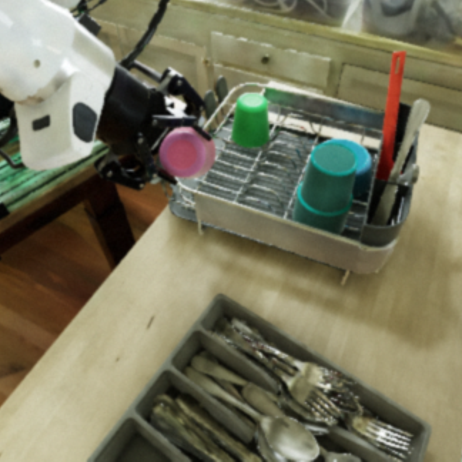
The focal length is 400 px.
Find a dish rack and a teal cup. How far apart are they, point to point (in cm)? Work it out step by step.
Dish rack: pixel (325, 109), depth ≈ 78.6 cm
Teal cup: pixel (332, 180), depth ≈ 54.1 cm
Offset across the image ≈ 15.3 cm
Depth offset = 78.6 − 54.1 = 24.5 cm
Straight-line distance = √(offset across the image² + depth offset²) = √(15.3² + 24.5²) = 28.9 cm
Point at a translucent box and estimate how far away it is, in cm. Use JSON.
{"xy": [434, 4], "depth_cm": 107.4}
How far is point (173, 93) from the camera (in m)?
0.43
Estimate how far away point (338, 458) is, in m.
0.46
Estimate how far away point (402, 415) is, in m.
0.47
